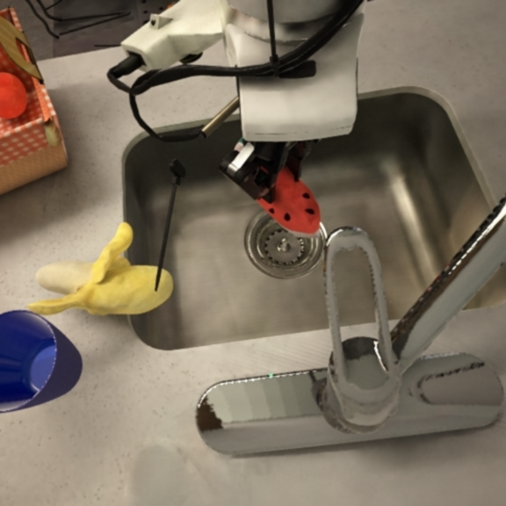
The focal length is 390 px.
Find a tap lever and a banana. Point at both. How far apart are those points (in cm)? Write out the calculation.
Tap lever: pixel (352, 385), depth ~ 24.3 cm
Banana: pixel (103, 290), depth ~ 33.8 cm
Gap across the image ~ 19.1 cm
Depth gap = 33.8 - 24.3 = 9.5 cm
Distance = sqrt(gap across the image**2 + depth gap**2) = sqrt(19.1**2 + 9.5**2) = 21.3 cm
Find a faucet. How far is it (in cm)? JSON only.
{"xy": [461, 402], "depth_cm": 31.3}
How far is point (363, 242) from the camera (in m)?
0.233
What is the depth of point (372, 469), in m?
0.313
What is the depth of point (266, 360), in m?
0.353
